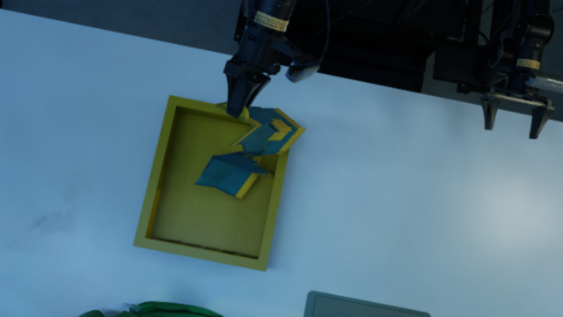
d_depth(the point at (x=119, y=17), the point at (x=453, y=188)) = 0.80 meters
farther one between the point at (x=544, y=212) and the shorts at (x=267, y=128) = the point at (x=544, y=212)
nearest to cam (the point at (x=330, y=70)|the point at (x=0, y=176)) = the point at (x=0, y=176)
